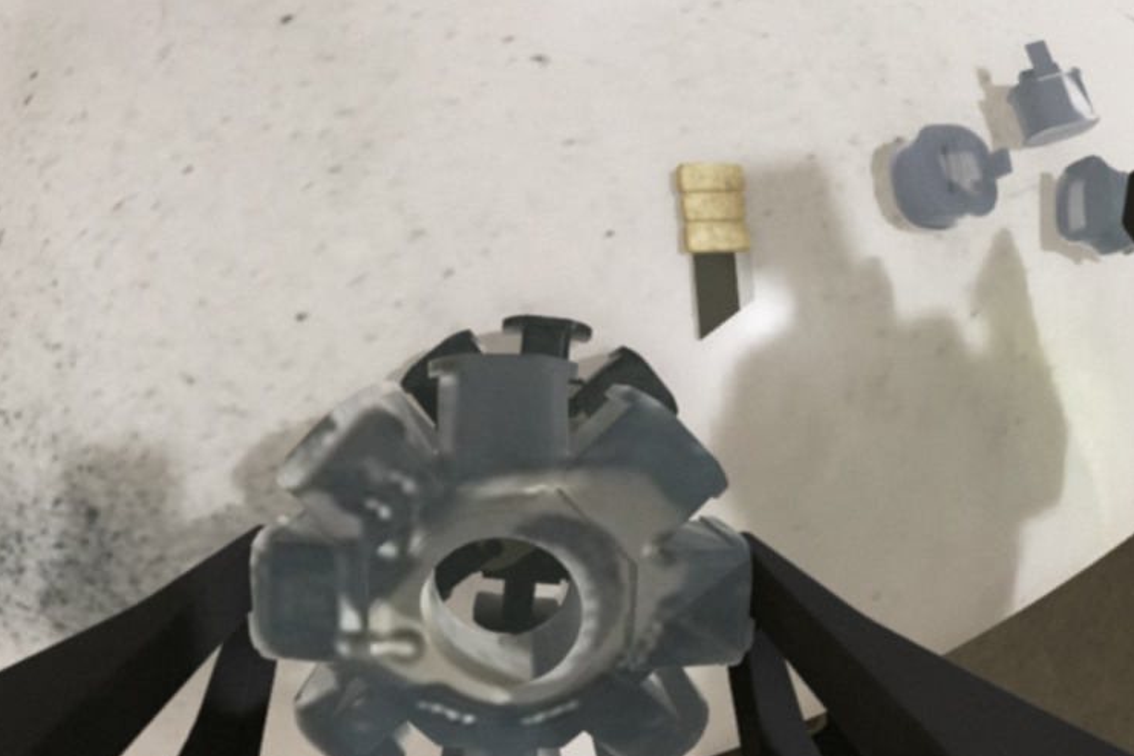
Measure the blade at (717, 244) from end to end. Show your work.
Actual size ≈ 4.5 cm
Endpoints: (708, 163), (727, 319)
Size in pixels = √((727 - 708)² + (319 - 163)²) = 157 px
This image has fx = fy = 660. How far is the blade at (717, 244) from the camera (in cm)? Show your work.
Distance from the camera = focal length × actual size / size in pixels = 660 × 4.5 / 157 = 18.9 cm
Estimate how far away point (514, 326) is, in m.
0.16
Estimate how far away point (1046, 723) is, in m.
0.04
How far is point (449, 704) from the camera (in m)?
0.09
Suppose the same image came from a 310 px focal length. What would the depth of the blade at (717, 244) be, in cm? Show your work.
Distance from the camera = focal length × actual size / size in pixels = 310 × 4.5 / 157 = 8.9 cm
